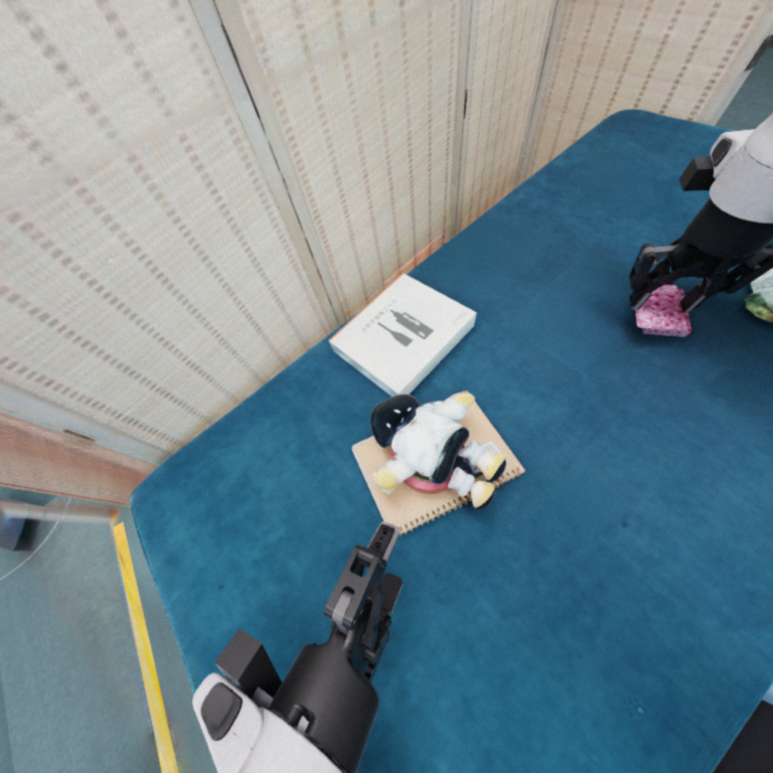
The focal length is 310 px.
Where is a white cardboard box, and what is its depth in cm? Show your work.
Position in the image: (409, 307)
Endpoints: (362, 374), (439, 293)
Size in the image = √((439 - 362)² + (374 - 293)²) = 112 px
Actual size ≈ 20.7 cm
Depth = focal length · actual size / size in the image = 310 · 20.7 / 112 = 57.3 cm
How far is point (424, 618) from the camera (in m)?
0.397
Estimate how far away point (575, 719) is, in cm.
33.4
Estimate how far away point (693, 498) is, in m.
0.399
